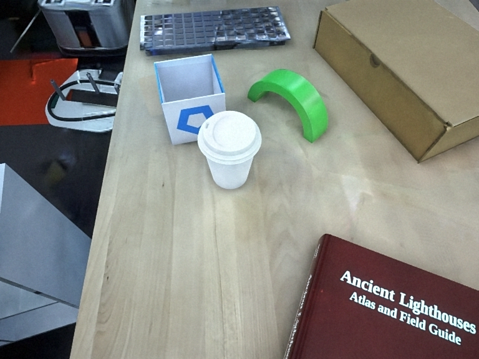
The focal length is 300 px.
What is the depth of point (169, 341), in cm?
35.0
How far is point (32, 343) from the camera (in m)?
1.111
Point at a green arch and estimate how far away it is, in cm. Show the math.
Location: (314, 108)
Edge pixels: (262, 77), (327, 124)
Size in pixels = sqrt((327 - 262)^2 + (124 - 77)^2) = 80 px
Physical size: about 13.1 cm
Distance = focal length * physical size / size in pixels = 300 * 13.1 / 80 = 49.1 cm
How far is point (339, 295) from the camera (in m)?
0.342
